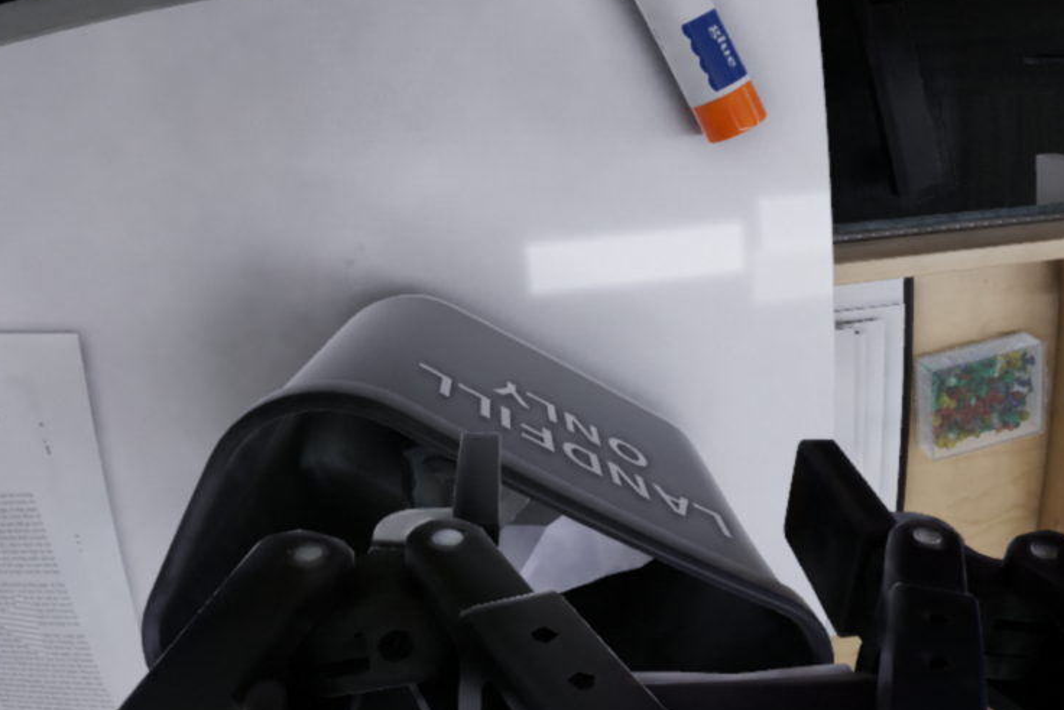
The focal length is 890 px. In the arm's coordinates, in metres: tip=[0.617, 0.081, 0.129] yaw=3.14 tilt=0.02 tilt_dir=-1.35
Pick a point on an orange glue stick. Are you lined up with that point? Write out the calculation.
Orange glue stick: pixel (719, 116)
Going straight down, the gripper lands at: (574, 254)
Offset right in the image ≈ 0.051 m
Offset up in the image ≈ 0.063 m
Image right, in the arm's axes = (cos(yaw), sin(yaw)) = (cos(3.14), sin(3.14)) = (-1.000, 0.002)
Image up, in the arm's axes = (-sin(yaw), cos(yaw)) = (-0.002, -1.000)
Move = offset right × image right + offset up × image up = 0.051 × (-1.000, 0.002) + 0.063 × (-0.002, -1.000) = (-0.051, -0.063) m
Target = tip + move = (0.617, 0.081) + (-0.051, -0.063) = (0.566, 0.018) m
Distance to move = √((-0.051)² + (-0.063)²) = 0.081 m
Lined up (within 0.02 m)? 0.081 ≥ 0.02, so no
